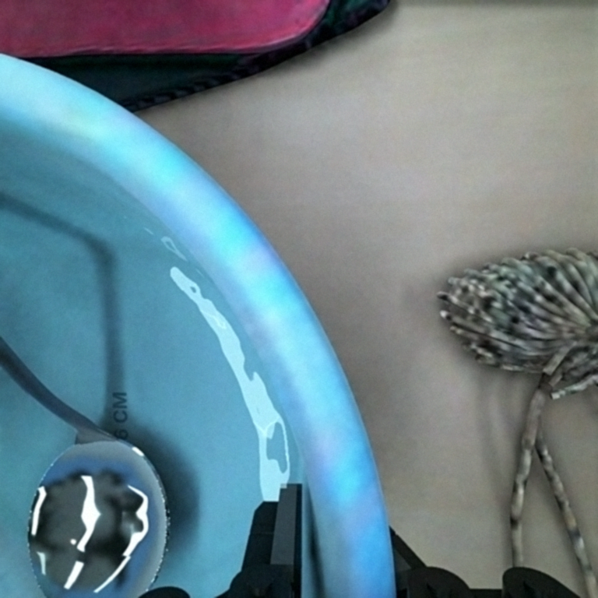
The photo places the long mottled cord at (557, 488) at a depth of 0.197 m.
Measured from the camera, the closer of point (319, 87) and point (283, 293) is point (283, 293).
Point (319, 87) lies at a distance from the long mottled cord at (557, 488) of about 0.262 m.
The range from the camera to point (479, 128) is 0.211 m.
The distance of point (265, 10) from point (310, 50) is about 0.033 m.
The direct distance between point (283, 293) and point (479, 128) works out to 0.198 m.
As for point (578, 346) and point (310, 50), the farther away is point (310, 50).
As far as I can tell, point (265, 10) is 0.223 m from the camera.
